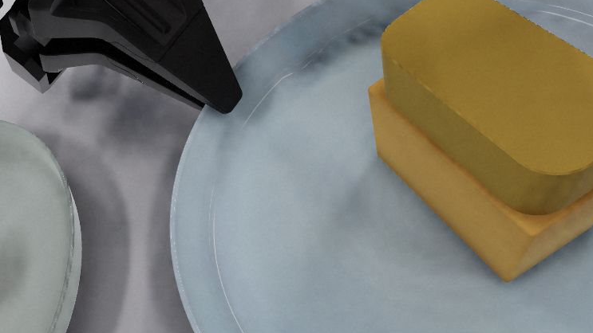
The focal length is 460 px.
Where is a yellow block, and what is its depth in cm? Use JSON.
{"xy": [519, 170], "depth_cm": 9.7}
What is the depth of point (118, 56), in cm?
18.2
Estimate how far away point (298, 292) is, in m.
0.159
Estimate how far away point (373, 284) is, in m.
0.152
